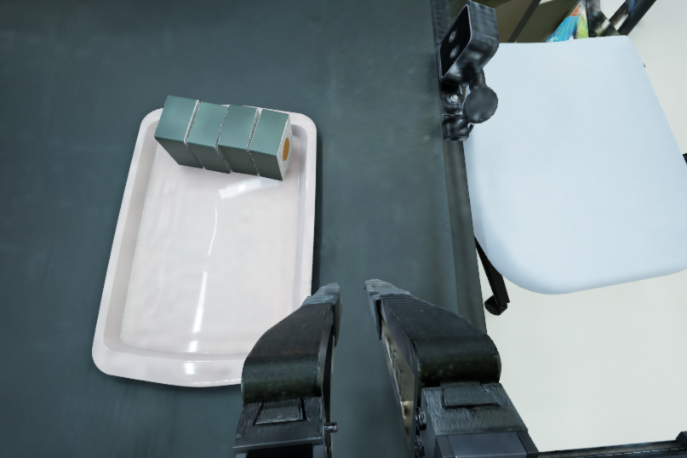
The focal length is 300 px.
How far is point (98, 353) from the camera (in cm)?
20.6
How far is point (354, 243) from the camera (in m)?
0.24
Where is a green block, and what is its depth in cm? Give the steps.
Position in the image: (237, 117)
Endpoints: (237, 172), (239, 105)
Span in the image = sqrt((239 - 237)^2 + (172 - 105)^2) = 67 px
Actual span: about 5.0 cm
Distance from the camera = focal length * actual span / span in the image = 300 * 5.0 / 67 = 22.4 cm
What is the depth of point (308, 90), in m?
0.28
